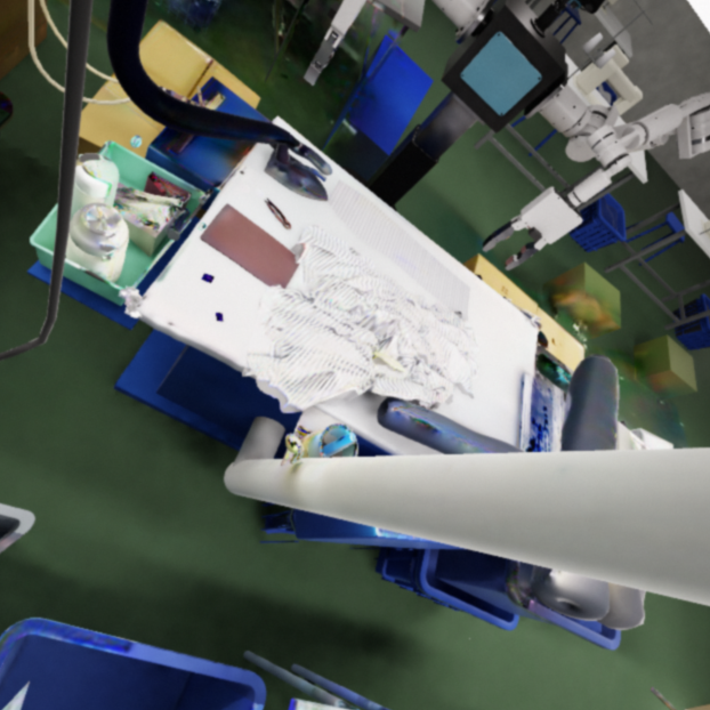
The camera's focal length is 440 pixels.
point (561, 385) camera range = 189 centimeters
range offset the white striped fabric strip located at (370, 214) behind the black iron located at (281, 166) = 20 centimeters
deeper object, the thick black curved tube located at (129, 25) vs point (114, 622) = Point (114, 622)
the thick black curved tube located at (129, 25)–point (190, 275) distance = 49 centimeters
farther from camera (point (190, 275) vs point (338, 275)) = Point (338, 275)
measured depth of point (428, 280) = 152 centimeters
